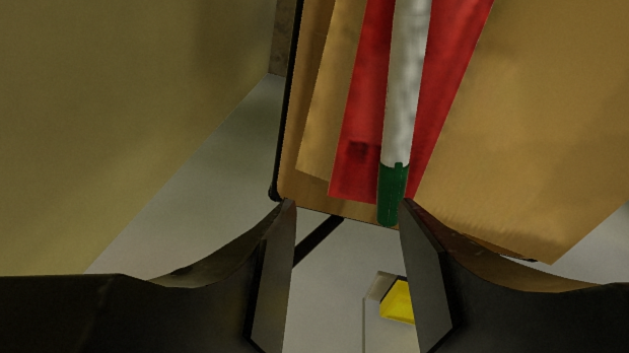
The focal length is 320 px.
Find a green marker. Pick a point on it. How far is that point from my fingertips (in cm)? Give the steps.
Where the fingertips would meet: pixel (345, 196), depth: about 14.4 cm
Green marker: pixel (415, 20), depth: about 13.4 cm
Ahead = object depth - fingertip depth = 13.4 - 14.4 = -1.0 cm
Right of the fingertips: about 2.9 cm
Down from the fingertips: about -7.5 cm
Straight-line distance = sqrt(ahead^2 + right^2 + down^2) = sqrt((-1.0)^2 + 2.9^2 + (-7.5)^2) = 8.1 cm
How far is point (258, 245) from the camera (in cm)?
9.7
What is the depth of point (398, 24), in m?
0.138
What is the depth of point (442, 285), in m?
0.086
